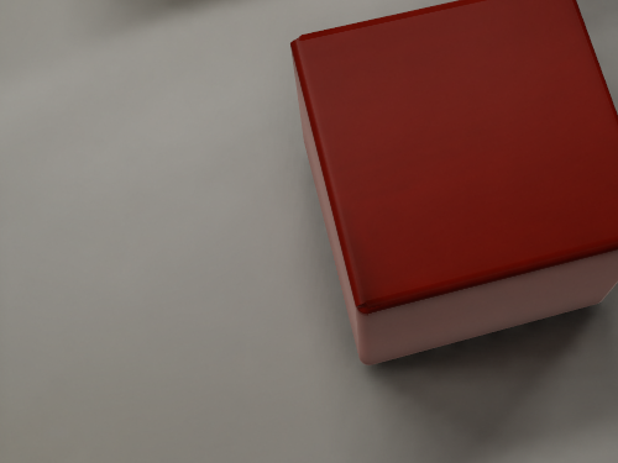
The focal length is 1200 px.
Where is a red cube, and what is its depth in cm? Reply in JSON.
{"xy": [481, 204], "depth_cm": 19.0}
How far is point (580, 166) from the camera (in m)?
0.193
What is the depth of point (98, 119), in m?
0.249
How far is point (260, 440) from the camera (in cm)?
22.4
